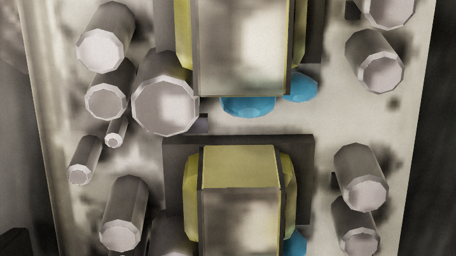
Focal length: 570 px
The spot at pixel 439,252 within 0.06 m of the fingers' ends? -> Yes.
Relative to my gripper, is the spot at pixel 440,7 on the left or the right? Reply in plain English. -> Aligning the TCP with the spot at pixel 440,7 requires a shift to the right.
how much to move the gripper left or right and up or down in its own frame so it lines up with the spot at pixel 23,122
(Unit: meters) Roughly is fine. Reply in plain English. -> To center the spot at pixel 23,122 on the tool axis, the gripper moves 0.04 m to the left and 0.03 m up.
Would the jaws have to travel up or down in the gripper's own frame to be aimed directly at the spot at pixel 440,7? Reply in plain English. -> For pointing at the spot at pixel 440,7, the required vertical shift in the gripper's own frame is up.
